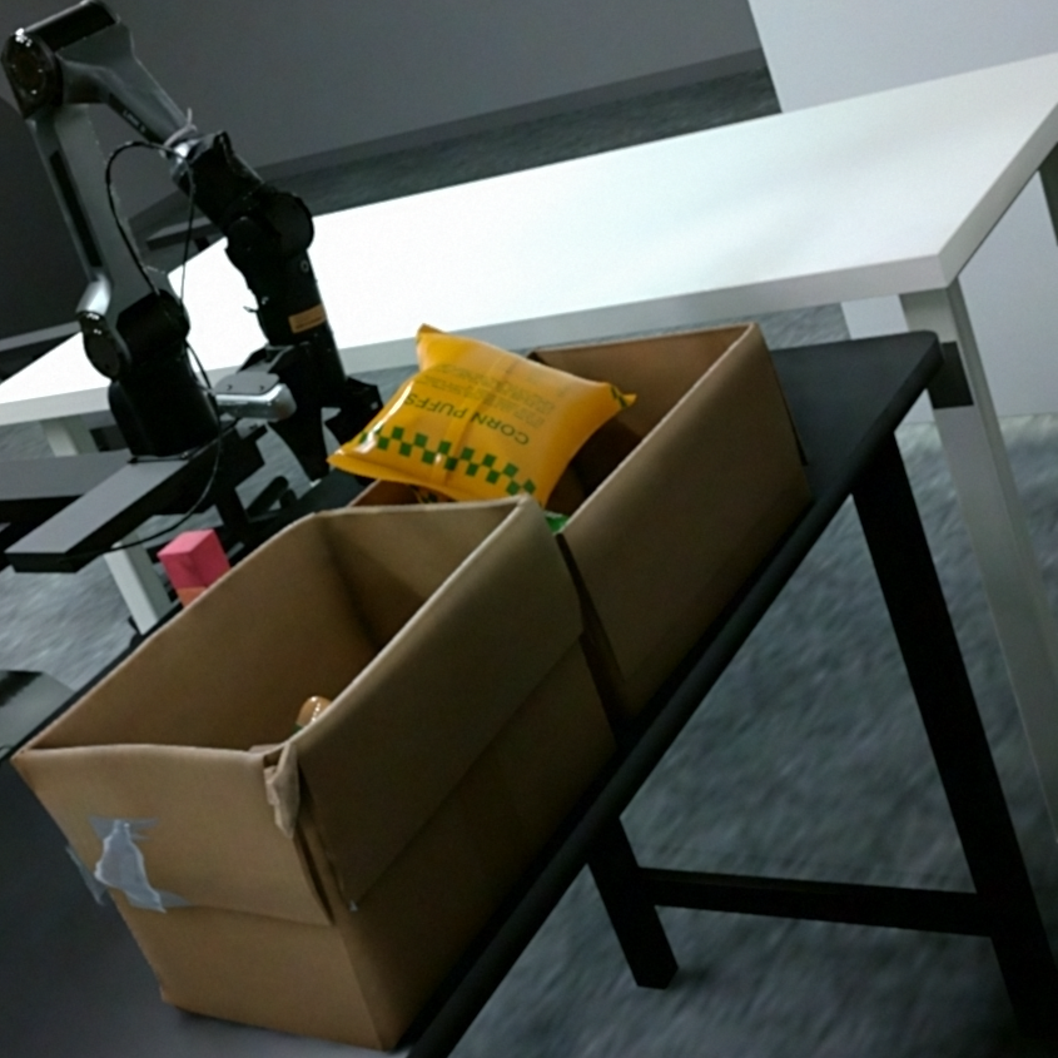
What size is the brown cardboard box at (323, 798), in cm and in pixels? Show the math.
Physical span: about 33.0 cm
Edge pixels: (141, 950), (575, 591)
Apparent span = sqrt((575 - 141)^2 + (950 - 591)^2) = 563 px
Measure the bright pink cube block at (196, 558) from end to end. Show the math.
Physical span: about 4.9 cm
Edge pixels: (167, 573), (221, 546)
Apparent span = sqrt((221 - 167)^2 + (573 - 546)^2) = 60 px
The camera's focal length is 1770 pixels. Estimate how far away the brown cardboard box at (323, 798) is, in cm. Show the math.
Distance = focal length * physical span / apparent span = 1770 * 33.0 / 563 = 103.7 cm
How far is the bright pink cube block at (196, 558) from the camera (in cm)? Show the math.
Distance = focal length * physical span / apparent span = 1770 * 4.9 / 60 = 144.6 cm
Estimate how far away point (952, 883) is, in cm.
205.7
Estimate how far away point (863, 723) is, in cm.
241.8
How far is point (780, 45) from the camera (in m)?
2.993
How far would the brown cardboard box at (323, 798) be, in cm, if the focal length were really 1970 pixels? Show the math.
Distance = focal length * physical span / apparent span = 1970 * 33.0 / 563 = 115.5 cm
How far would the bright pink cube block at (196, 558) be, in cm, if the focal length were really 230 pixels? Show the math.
Distance = focal length * physical span / apparent span = 230 * 4.9 / 60 = 18.8 cm
